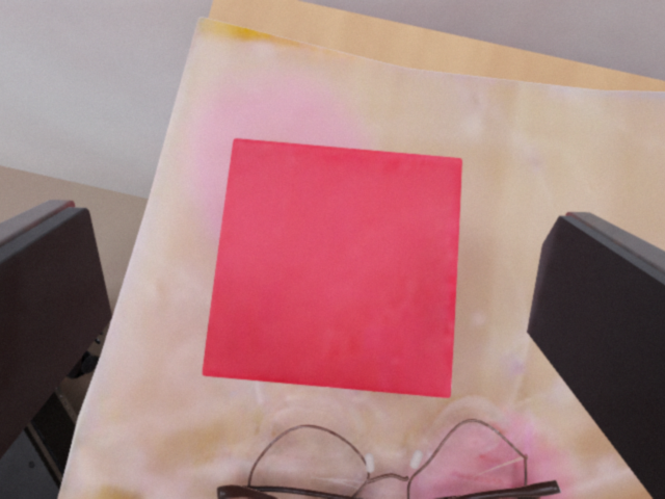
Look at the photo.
Looking through the camera, the red box seen at (294, 270) is about 11.2 centimetres away.
The vector from the spot at (304, 54) to the red box seen at (294, 270) has a length of 15.3 centimetres.
In the real scene, the spot at (526, 272) and the spot at (546, 279) are separated by 14.5 centimetres, point to point.
The camera is separated from the spot at (526, 272) by 20.9 centimetres.
The picture puts the spot at (546, 279) at a depth of 7.6 centimetres.
The spot at (516, 145) sits 21.8 centimetres from the camera.
